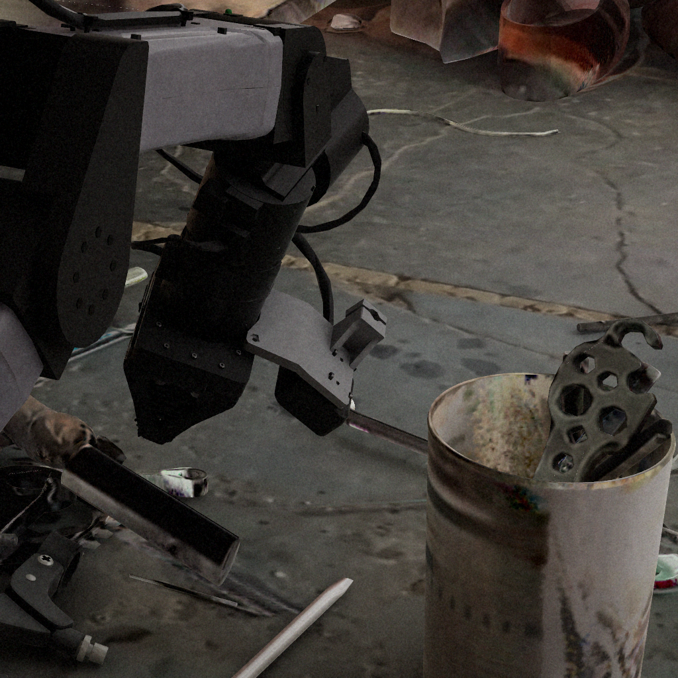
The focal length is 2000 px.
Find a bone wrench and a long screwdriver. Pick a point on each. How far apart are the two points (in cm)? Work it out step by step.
Bone wrench: pixel (616, 399), depth ≈ 97.8 cm
Long screwdriver: pixel (301, 618), depth ≈ 105.6 cm
Gap in the image plane ≈ 19.6 cm
Depth gap = 105.6 - 97.8 = 7.8 cm
Total distance = √(gap in the image plane² + depth gap²) = √(19.6² + 7.8²) = 21.1 cm
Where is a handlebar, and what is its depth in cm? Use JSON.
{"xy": [153, 511], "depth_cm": 106.0}
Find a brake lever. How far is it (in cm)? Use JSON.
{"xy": [45, 622], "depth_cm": 101.7}
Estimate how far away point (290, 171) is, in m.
1.053
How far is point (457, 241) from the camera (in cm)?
161.4
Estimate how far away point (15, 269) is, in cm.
76.9
